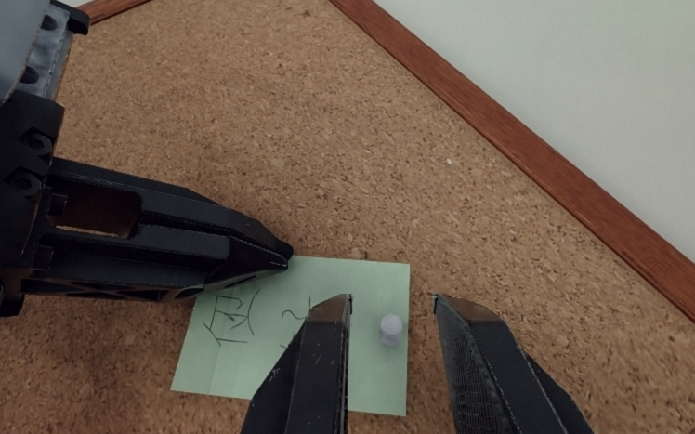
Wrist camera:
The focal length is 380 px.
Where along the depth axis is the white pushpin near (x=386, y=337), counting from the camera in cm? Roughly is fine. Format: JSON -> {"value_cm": 13}
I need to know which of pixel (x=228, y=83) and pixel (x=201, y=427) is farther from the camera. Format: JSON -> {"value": "pixel (x=228, y=83)"}
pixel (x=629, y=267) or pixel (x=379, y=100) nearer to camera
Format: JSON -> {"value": "pixel (x=629, y=267)"}
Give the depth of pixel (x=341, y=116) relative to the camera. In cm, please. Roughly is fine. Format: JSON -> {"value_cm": 18}
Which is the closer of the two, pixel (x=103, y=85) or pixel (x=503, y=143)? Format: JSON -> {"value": "pixel (x=503, y=143)"}
